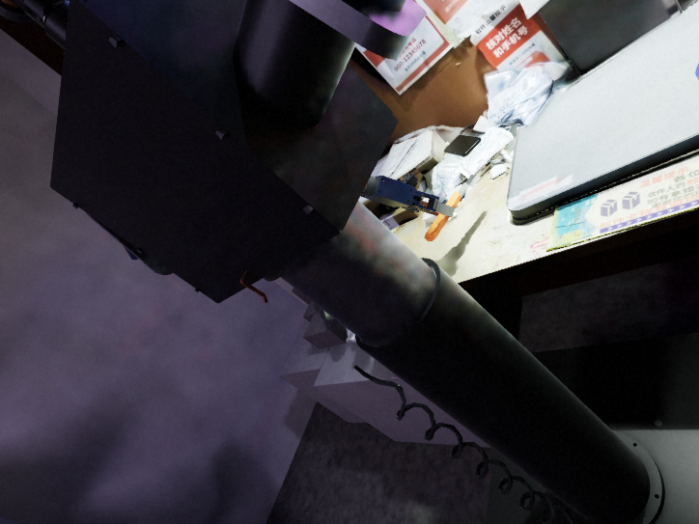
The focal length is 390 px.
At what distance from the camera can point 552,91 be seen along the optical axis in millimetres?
987

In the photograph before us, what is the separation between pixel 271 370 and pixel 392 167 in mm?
1581

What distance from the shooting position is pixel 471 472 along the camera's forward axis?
139.3 cm

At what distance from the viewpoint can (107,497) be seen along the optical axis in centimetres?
168.8

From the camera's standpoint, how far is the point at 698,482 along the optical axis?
66.4 centimetres

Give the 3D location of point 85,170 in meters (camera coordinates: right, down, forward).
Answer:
(-0.274, -0.095, 0.400)

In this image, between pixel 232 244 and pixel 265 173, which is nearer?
pixel 265 173

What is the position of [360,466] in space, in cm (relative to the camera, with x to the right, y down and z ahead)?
(5.0, 93.9, 181.1)

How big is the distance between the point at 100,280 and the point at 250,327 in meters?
0.814

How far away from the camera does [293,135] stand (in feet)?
1.076

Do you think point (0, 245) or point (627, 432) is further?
point (0, 245)

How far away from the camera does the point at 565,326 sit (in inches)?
58.41

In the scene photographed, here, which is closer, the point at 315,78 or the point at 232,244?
the point at 315,78

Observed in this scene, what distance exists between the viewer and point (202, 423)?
2.006 m

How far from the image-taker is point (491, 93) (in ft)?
3.559

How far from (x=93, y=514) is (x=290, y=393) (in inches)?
41.30

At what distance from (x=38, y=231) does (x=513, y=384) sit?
2.125m
